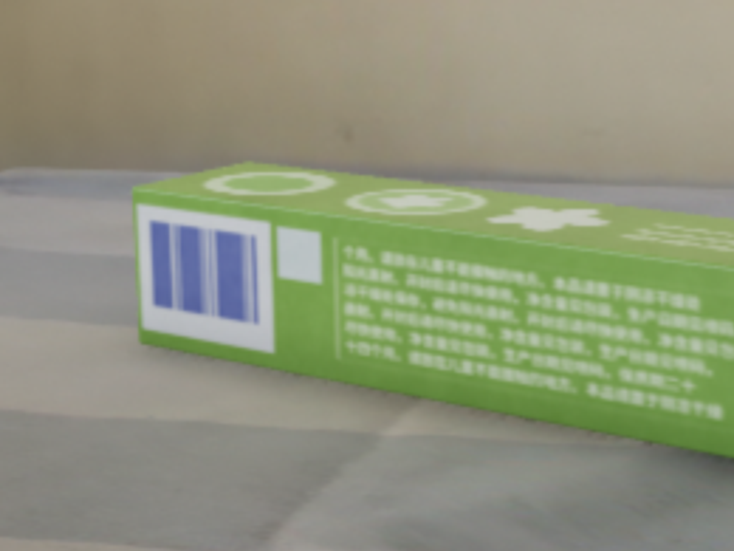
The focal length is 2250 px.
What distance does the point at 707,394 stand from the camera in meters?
0.344

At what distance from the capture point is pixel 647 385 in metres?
0.351

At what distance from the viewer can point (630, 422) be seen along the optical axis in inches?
13.95

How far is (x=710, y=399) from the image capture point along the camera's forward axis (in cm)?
34.4

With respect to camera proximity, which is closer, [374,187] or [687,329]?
[687,329]

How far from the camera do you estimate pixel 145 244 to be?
0.416 meters

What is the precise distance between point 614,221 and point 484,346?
30 mm

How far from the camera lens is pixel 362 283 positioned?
0.384 meters

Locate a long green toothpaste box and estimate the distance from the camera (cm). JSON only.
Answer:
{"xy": [724, 317], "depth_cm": 34.0}

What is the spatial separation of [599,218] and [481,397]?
0.117ft

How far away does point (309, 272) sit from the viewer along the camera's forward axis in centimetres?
39.2

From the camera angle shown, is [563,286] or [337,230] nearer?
[563,286]

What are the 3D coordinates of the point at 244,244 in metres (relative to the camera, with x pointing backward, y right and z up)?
(-0.400, -0.022, 0.006)

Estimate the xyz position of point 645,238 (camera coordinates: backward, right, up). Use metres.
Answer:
(-0.359, 0.044, 0.006)

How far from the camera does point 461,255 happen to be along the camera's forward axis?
37.0 cm

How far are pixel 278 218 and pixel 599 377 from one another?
69 mm

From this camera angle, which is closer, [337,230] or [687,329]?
[687,329]

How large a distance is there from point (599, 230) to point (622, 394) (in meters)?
0.029
